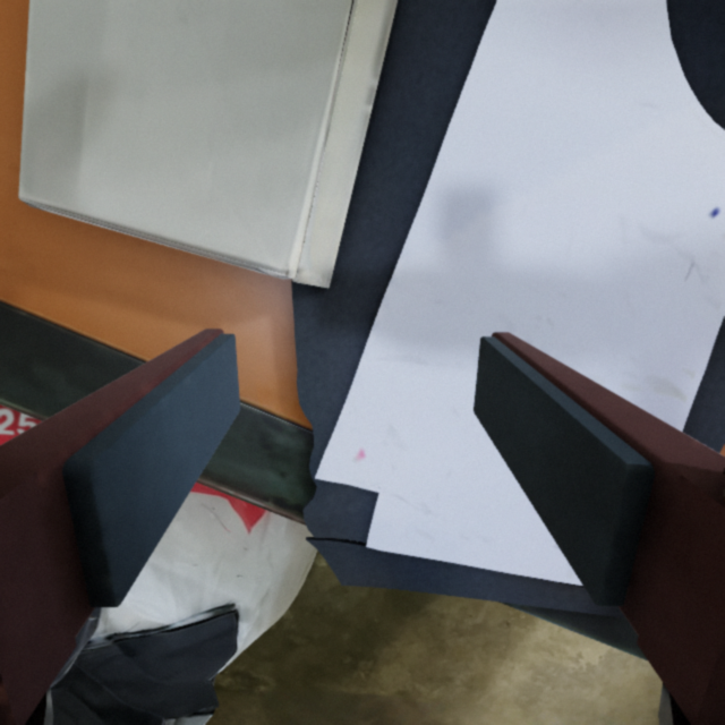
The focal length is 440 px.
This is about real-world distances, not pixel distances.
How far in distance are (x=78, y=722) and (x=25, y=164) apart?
0.463 metres

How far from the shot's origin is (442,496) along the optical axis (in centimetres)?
28.3

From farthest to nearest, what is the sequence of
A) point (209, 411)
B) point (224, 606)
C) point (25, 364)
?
point (224, 606)
point (25, 364)
point (209, 411)

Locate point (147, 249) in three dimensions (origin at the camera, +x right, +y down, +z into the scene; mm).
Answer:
(-125, -66, 258)

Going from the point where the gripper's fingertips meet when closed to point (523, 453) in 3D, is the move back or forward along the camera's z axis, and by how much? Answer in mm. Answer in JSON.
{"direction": "back", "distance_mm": 34}

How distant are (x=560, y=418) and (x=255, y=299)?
0.739ft

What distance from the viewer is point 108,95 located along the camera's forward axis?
0.206 meters

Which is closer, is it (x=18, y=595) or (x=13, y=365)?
(x=18, y=595)

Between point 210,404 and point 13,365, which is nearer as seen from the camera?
point 210,404

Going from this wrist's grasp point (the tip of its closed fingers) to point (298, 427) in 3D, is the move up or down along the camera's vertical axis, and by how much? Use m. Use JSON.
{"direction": "down", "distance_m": 0.040}

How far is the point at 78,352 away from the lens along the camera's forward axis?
0.900 ft

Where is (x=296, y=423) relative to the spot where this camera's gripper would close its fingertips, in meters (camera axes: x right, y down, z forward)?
(-0.041, 0.037, 0.172)

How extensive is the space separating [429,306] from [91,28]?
206 mm

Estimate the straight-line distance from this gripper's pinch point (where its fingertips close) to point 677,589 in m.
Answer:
0.077

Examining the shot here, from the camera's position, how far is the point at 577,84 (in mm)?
224

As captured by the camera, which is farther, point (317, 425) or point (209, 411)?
point (317, 425)

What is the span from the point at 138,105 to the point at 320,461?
0.212m

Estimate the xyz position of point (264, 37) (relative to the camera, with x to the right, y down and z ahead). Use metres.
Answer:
(-0.044, -0.147, 0.201)

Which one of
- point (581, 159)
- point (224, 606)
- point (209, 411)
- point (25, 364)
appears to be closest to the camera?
point (209, 411)

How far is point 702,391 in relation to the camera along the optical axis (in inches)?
10.39

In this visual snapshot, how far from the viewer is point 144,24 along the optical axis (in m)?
0.198

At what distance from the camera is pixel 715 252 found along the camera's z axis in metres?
0.242

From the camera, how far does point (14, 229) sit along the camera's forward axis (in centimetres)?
25.8

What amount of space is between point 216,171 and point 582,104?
18.7cm

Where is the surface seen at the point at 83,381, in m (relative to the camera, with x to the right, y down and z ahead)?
(-0.176, 0.012, 0.279)

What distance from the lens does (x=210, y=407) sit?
85 millimetres

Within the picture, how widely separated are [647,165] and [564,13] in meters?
0.086
